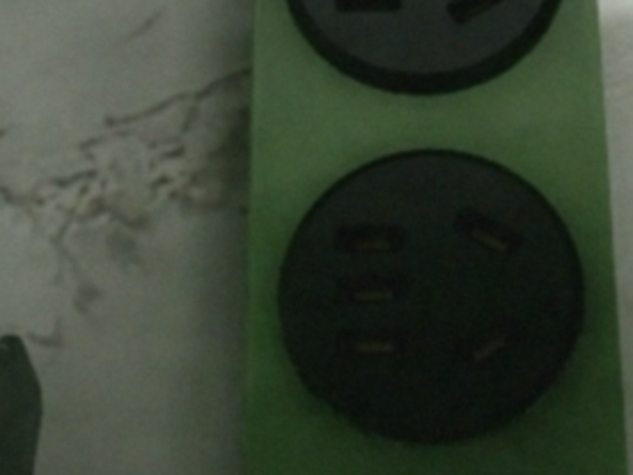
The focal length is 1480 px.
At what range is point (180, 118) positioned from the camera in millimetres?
222

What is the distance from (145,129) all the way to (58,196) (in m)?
0.016

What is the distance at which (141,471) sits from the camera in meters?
0.206

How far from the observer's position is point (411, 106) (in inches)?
7.38

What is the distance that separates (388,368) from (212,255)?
0.158ft

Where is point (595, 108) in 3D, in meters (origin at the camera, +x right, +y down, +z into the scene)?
(0.035, -0.016, 0.185)

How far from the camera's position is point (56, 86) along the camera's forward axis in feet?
0.738

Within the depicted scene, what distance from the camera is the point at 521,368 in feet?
0.568

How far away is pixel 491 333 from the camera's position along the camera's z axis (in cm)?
17.7

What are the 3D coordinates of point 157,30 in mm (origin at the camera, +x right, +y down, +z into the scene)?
(-24, -31, 226)

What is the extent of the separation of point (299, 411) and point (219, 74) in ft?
0.216

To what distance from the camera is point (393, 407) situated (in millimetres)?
173

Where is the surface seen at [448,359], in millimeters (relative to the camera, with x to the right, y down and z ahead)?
(16, 14, 174)

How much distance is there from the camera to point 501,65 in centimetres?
18.6

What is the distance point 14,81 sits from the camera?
226 millimetres
